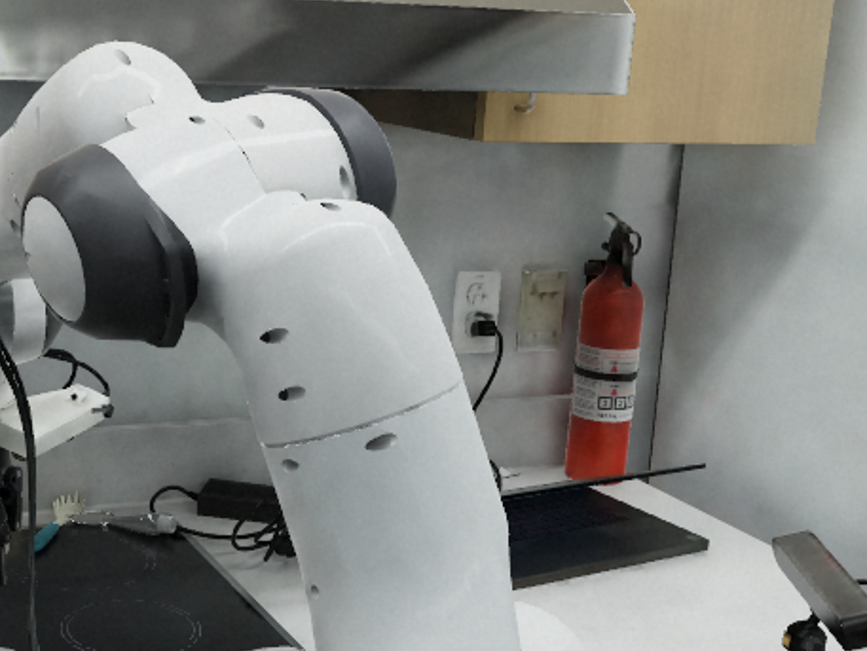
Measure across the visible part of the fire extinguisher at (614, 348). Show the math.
True size ≈ 8.2 cm
Edges: (576, 345), (638, 350)
Apparent size = √((638 − 576)² + (350 − 345)²) = 62 px
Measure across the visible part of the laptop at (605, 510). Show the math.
True size ≈ 11.1 cm
Edges: (600, 476), (615, 569)
Apparent size = √((615 − 600)² + (569 − 476)²) = 94 px
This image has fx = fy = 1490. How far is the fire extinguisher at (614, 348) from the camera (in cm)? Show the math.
Depth = focal length × true size ÷ apparent size = 1490 × 8.2 ÷ 62 = 197.1 cm
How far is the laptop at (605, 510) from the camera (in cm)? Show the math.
Depth = focal length × true size ÷ apparent size = 1490 × 11.1 ÷ 94 = 175.9 cm
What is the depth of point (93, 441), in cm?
184.4
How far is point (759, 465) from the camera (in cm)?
195.5
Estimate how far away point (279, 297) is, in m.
0.727
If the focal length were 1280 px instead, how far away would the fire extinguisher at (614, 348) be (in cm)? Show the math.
Depth = focal length × true size ÷ apparent size = 1280 × 8.2 ÷ 62 = 169.3 cm
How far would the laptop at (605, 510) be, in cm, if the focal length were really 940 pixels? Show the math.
Depth = focal length × true size ÷ apparent size = 940 × 11.1 ÷ 94 = 111.0 cm
